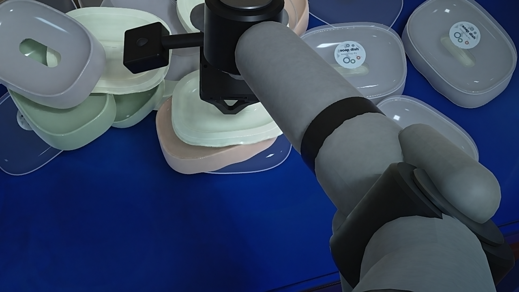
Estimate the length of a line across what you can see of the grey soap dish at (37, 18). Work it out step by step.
True size ≈ 9.9 cm
Opposite edges: (22, 95), (64, 13)
Size in the image = √((64 − 22)² + (95 − 13)²) = 92 px
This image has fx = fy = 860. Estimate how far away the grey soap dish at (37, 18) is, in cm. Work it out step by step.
Depth = focal length × true size ÷ size in the image = 860 × 9.9 ÷ 92 = 92.5 cm
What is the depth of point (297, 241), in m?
0.950
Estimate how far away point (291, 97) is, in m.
0.605
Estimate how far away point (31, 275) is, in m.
0.935
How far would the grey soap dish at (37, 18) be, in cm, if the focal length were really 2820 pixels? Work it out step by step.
Depth = focal length × true size ÷ size in the image = 2820 × 9.9 ÷ 92 = 303.5 cm
